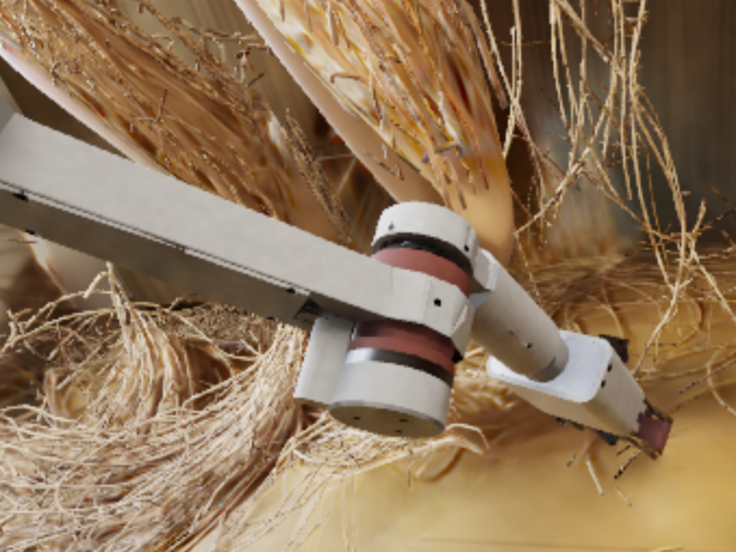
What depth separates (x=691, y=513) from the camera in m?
0.346

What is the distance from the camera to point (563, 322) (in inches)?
27.61

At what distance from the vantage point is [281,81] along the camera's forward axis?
0.784 meters

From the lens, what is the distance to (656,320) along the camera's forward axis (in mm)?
625

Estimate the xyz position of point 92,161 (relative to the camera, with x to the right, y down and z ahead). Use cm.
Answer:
(-7.1, -3.0, 20.1)

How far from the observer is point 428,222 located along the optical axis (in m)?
0.226

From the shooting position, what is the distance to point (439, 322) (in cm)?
20.4

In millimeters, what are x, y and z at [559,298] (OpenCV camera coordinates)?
(316, 39, 773)

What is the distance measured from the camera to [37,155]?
0.197 m

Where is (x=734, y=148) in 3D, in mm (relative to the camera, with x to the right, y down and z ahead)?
(578, -201, 705)

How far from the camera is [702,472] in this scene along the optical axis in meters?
0.377

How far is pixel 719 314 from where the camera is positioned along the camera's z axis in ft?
1.927
